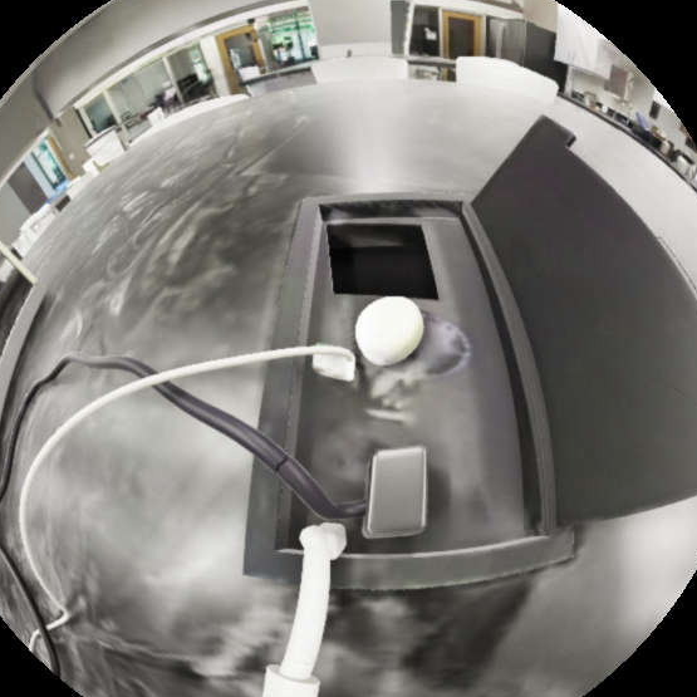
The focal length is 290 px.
Taking the spot at pixel (394, 575) as the reference, the spot at pixel (183, 202) is farther away by 15.4 cm.
Taking the white power cable at pixel (297, 682) as the reference, the white round plug at pixel (376, 338) is farther away by 8.9 cm.
Taking the spot at pixel (386, 658) as the reference, the black outlet lid at pixel (600, 291) is farther away by 2.4 cm.
Taking the spot at pixel (283, 446) as the reference, the spot at pixel (14, 289) is farther away by 4.0 cm.
A string stretched from the black outlet lid at pixel (600, 291) to the white round plug at pixel (376, 338) would measure 10.0 cm.
The scene depth at the spot at pixel (555, 240) is 10.7 cm.
The camera is separated from the spot at pixel (575, 235) by 9.5 cm.
The direct distance between the spot at pixel (14, 289) and the white power cable at pixel (297, 682) works out to 36.7 cm.
